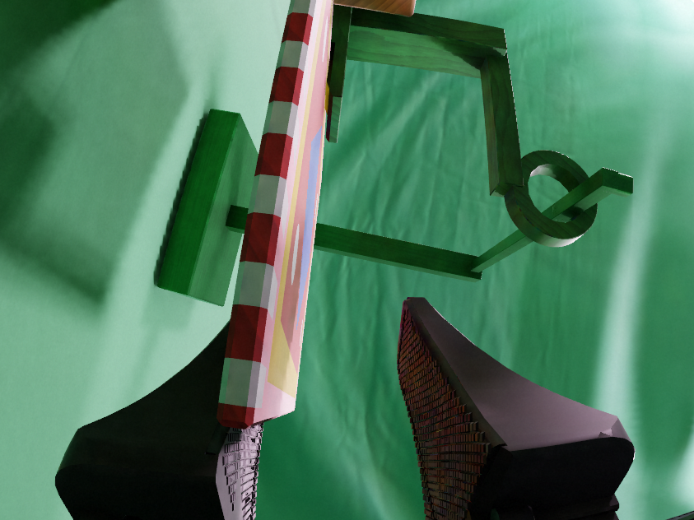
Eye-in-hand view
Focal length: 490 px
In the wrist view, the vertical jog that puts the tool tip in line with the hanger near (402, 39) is 7.1 cm up.
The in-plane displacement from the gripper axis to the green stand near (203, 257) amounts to 6.9 cm to the left and 4.8 cm down.
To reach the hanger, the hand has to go right.
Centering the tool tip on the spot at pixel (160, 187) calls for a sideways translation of 8.5 cm to the left.
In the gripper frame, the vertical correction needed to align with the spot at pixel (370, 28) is 7.5 cm up.
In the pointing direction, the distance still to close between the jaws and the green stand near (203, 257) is 13.4 cm.
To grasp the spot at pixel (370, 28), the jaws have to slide right.
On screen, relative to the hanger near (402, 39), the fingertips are lower.
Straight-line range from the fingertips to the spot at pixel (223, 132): 18.1 cm.
